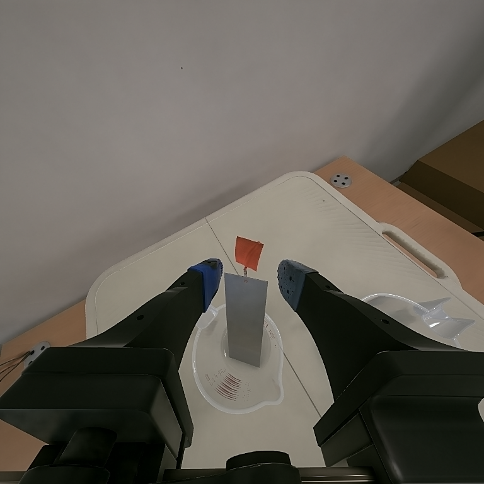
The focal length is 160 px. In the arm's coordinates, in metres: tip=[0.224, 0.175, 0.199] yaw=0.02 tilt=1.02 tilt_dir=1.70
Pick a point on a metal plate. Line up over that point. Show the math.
Metal plate: pixel (248, 299)
Spot straight below the gripper: (258, 297)
Error right in the image ≈ -0.007 m
Error up in the image ≈ -0.019 m
Image right, in the arm's axes = (cos(yaw), sin(yaw)) = (cos(0.02), sin(0.02)) = (1.000, 0.020)
Image up, in the arm's axes = (-sin(yaw), cos(yaw)) = (-0.020, 1.000)
Move = error right · image right + error up · image up = -0.007 · (1.000, 0.020) + (-0.019) · (-0.020, 1.000) = (-0.007, -0.019) m
Target = tip + move = (0.224, 0.175) + (-0.007, -0.019) = (0.217, 0.156) m
Length of the move = √((-0.007)² + (-0.019)²) = 0.02025 m
Already lined up (within 0.02 m)? 0.02025 ≥ 0.02, so no
